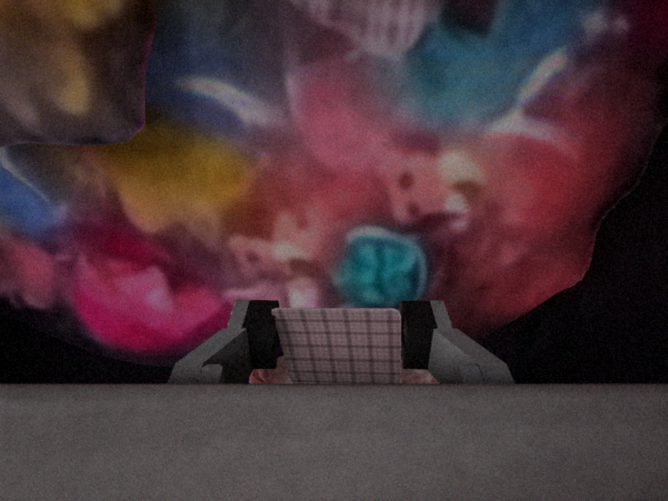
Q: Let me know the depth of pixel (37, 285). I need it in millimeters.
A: About 274 millimeters.
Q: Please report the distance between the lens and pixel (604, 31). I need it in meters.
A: About 0.143 meters.
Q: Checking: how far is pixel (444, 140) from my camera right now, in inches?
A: About 7.0 inches.
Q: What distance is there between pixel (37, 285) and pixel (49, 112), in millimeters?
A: About 156 millimeters.
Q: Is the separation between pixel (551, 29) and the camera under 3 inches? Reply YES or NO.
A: NO.
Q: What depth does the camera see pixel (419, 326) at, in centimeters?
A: About 14.6 centimeters.
